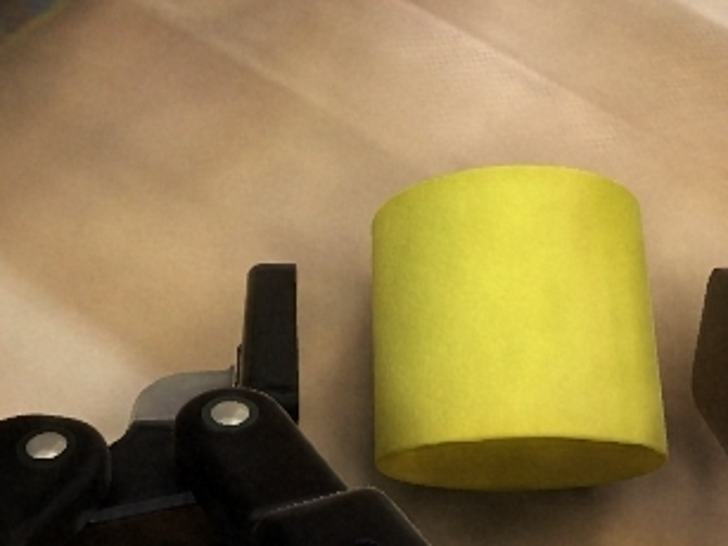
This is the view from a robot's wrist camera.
The camera sees point (622, 316) at a depth of 14.4cm.
The z-distance from the camera to the yellow cylinder at (487, 252) is 14.3cm.
The estimated depth of point (589, 236) from the camera is 14.5cm.
Measured in 3D, the distance from point (589, 483) to the yellow cylinder at (487, 252) is 4.1cm.
